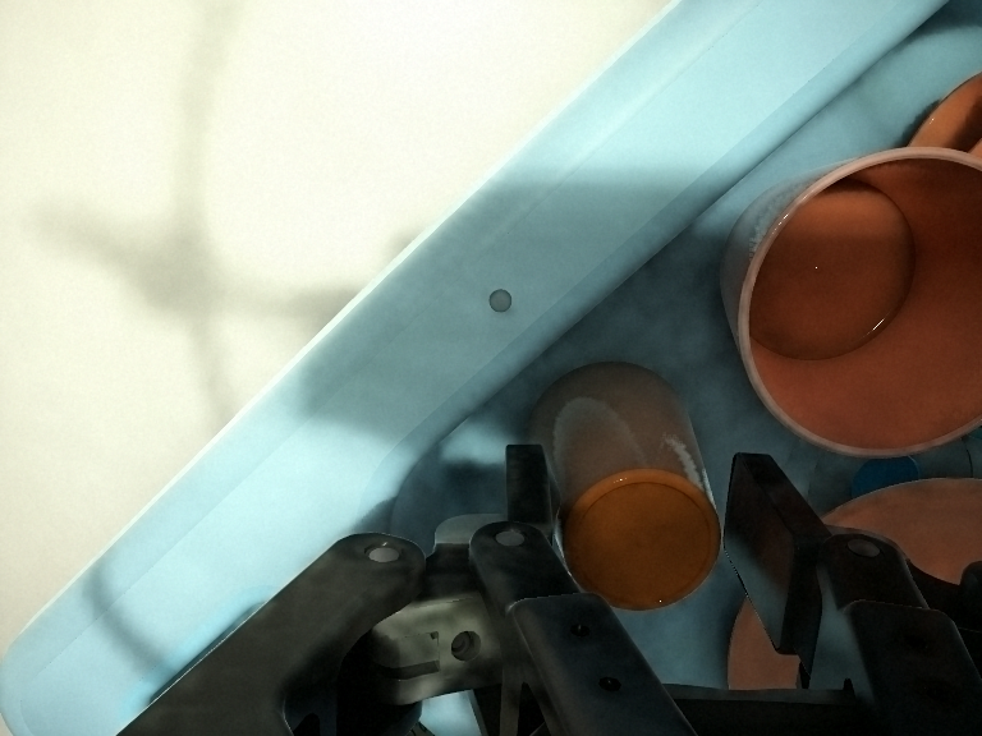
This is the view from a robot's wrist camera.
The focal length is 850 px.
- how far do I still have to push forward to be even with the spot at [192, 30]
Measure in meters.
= 0.079
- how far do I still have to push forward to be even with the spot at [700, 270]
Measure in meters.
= 0.038
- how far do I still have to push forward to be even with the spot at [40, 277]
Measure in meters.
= 0.079
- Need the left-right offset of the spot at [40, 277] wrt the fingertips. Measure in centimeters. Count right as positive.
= -15.7
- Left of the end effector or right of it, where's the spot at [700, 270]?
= right
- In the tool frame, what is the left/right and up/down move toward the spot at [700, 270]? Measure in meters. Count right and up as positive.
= (0.019, 0.038)
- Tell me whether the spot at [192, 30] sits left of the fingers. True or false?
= true
